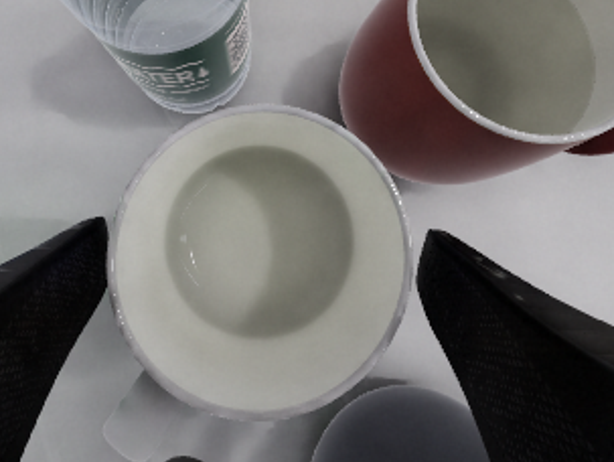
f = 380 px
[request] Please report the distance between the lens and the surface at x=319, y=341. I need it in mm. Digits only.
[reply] 151
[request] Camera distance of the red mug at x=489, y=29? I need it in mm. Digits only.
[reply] 138
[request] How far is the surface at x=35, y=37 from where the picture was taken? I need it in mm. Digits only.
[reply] 167
